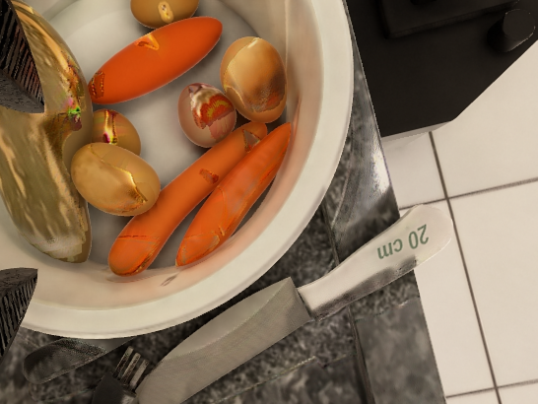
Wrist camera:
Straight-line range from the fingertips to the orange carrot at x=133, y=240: 90 mm.
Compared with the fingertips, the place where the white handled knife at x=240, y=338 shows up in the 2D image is lower.
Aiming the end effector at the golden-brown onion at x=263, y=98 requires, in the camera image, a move up.
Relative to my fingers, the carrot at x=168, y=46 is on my right.
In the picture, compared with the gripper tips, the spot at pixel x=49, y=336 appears lower.
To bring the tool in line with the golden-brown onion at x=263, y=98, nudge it right.
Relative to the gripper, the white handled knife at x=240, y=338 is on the right.
